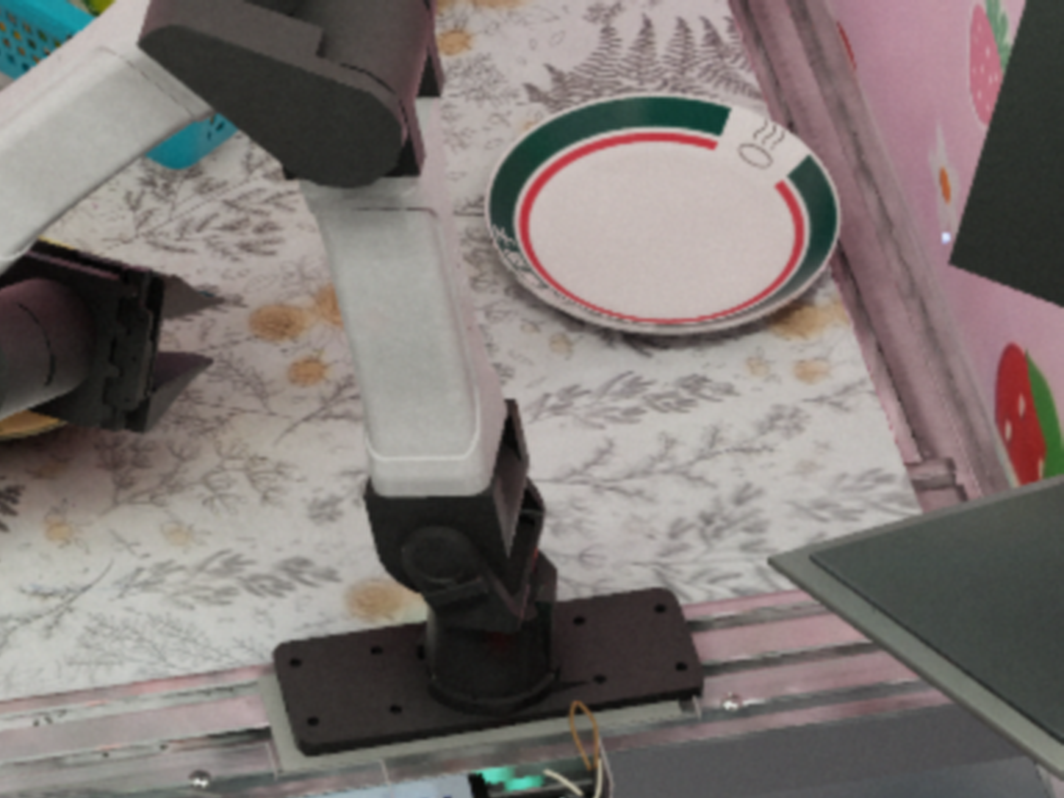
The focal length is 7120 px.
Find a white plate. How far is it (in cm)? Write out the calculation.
Pixel: (685, 170)
Edges: (485, 213), (839, 213)
Span in the image = 839 - 485 = 354 px
Real span: about 18.0 cm
Distance from the camera = focal length * real span / span in the image = 7120 * 18.0 / 354 = 362.0 cm
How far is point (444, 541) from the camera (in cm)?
329.3
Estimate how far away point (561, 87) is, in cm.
372.1
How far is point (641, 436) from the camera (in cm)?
353.6
